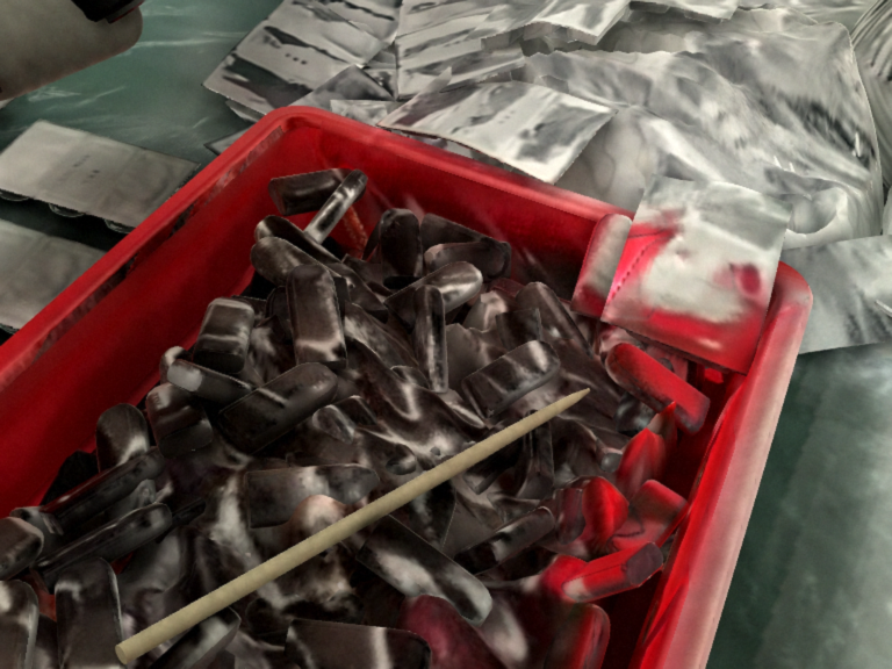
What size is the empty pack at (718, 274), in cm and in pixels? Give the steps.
Actual size ≈ 6.1 cm
Opposite edges: (624, 243), (770, 292)
Apparent size = sqrt((770 - 624)^2 + (292 - 243)^2) = 154 px
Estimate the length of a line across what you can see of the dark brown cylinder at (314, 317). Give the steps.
Actual size ≈ 1.8 cm
Opposite edges: (290, 321), (340, 314)
Apparent size = sqrt((340 - 290)^2 + (321 - 314)^2) = 50 px
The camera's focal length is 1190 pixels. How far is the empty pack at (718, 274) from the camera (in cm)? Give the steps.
Depth = focal length * actual size / apparent size = 1190 * 6.1 / 154 = 47.1 cm
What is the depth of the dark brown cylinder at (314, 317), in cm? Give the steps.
Depth = focal length * actual size / apparent size = 1190 * 1.8 / 50 = 42.8 cm
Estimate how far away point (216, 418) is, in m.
0.403
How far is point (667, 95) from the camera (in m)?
0.555
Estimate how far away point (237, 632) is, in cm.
36.0
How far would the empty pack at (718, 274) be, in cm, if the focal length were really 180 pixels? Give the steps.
Depth = focal length * actual size / apparent size = 180 * 6.1 / 154 = 7.1 cm
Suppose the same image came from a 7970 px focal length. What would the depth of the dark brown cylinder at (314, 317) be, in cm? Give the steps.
Depth = focal length * actual size / apparent size = 7970 * 1.8 / 50 = 286.9 cm
